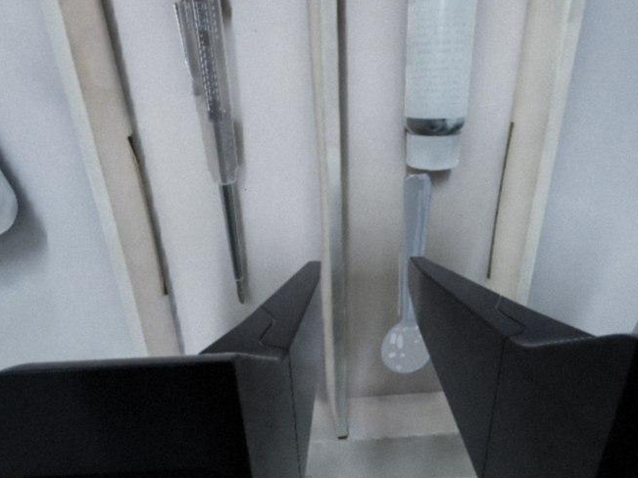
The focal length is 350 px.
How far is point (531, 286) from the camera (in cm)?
19.2
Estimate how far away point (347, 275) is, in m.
0.181
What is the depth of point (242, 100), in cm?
14.8
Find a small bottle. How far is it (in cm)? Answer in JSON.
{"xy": [441, 70], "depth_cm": 12.4}
